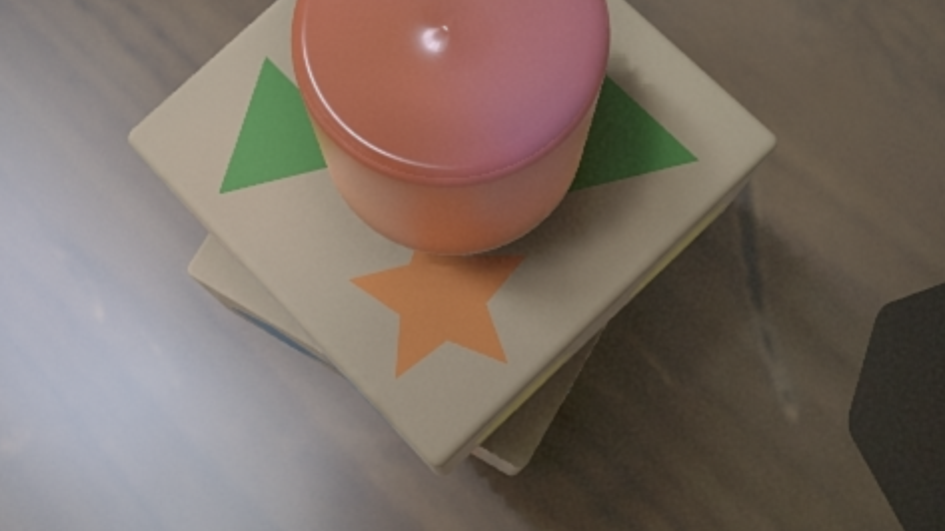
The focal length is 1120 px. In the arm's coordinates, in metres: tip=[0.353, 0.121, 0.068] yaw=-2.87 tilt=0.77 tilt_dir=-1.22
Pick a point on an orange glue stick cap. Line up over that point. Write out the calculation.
Orange glue stick cap: at (452, 12)
Where the gripper would land: (416, 398)
Offset right in the picture ≈ 0.004 m
Offset up in the picture ≈ 0.030 m
Picture right, in the arm's axes = (cos(yaw), sin(yaw)) = (cos(-2.87), sin(-2.87)) = (-0.963, -0.268)
Picture up, in the arm's axes = (-sin(yaw), cos(yaw)) = (0.268, -0.963)
Move = offset right × picture right + offset up × picture up = 0.004 × (-0.963, -0.268) + 0.030 × (0.268, -0.963) = (0.004, -0.030) m
New position = tip + move = (0.353, 0.121) + (0.004, -0.030) = (0.357, 0.091) m
Length of the move = √(0.004² + (-0.030)²) = 0.030 m
Lined up before moving (within 0.02 m)? 0.030 ≥ 0.02, so no
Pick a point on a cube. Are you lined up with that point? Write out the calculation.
Cube: at (230, 136)
Where the gripper would land: (416, 398)
Offset right in the picture ≈ -0.020 m
Offset up in the picture ≈ 0.028 m
Picture right, in the arm's axes = (cos(yaw), sin(yaw)) = (cos(-2.87), sin(-2.87)) = (-0.963, -0.268)
Picture up, in the arm's axes = (-sin(yaw), cos(yaw)) = (0.268, -0.963)
Move = offset right × picture right + offset up × picture up = -0.020 × (-0.963, -0.268) + 0.028 × (0.268, -0.963) = (0.027, -0.022) m
New position = tip + move = (0.353, 0.121) + (0.027, -0.022) = (0.380, 0.099) m
Length of the move = √(0.027² + (-0.022)²) = 0.035 m
Lined up (within 0.02 m)? 0.035 ≥ 0.02, so no
